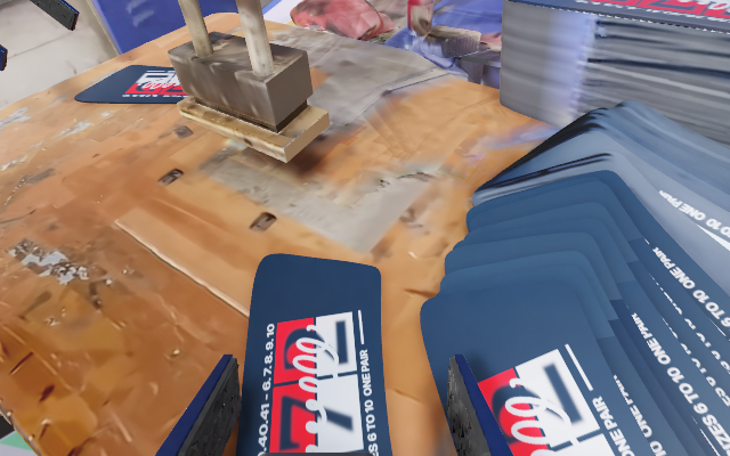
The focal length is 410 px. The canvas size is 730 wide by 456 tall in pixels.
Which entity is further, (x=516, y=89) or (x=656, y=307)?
(x=516, y=89)

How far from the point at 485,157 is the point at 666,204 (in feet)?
0.46

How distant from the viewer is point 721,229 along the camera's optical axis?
232 millimetres

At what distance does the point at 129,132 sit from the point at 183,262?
19.9 cm

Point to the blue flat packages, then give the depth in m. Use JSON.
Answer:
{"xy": [710, 258], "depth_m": 0.222}

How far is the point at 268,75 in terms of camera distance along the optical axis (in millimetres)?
253

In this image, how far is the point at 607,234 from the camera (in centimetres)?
23.3

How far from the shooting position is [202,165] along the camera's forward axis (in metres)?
0.36

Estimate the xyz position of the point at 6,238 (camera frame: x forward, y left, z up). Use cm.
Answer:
(31.0, 27.2, -0.8)

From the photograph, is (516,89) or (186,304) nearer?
(186,304)

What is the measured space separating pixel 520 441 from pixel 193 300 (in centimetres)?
20.3

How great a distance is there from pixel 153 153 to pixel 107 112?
11.0 centimetres

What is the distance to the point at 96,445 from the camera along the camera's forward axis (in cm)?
20.5

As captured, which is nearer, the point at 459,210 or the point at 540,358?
the point at 540,358

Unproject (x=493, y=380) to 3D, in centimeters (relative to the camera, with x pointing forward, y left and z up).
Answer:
(20.5, -6.4, -7.6)

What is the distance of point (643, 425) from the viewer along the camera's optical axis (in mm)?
172

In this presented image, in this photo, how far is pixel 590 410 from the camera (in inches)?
7.11

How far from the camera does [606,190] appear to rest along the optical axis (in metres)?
0.25
